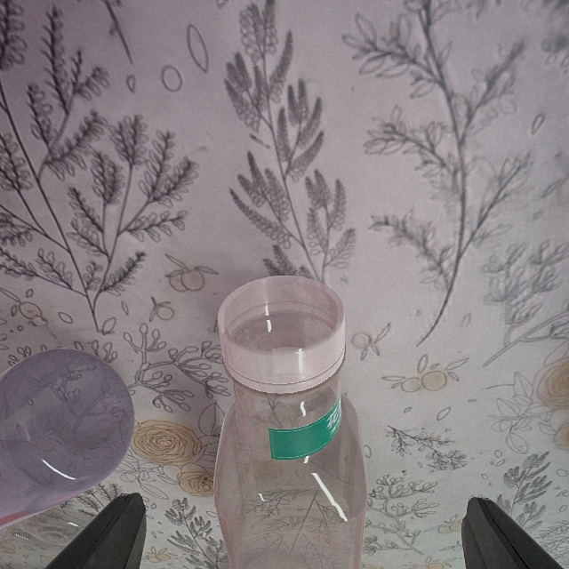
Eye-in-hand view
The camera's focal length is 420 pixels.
- How far away along the pointing direction is the clear plastic bottle at 265,454 from the gripper fingertips in cm? Leave out the unit.
= 4.3
- Say whether the clear plastic bottle at 265,454 is left of the gripper. True or false?
= true
- Describe the move, relative to the hand, that would put the fingertips at point 269,134. Answer in cm. Leave out the unit. Use signs: + is right and up and forward.
= (-1.1, 7.5, 7.3)
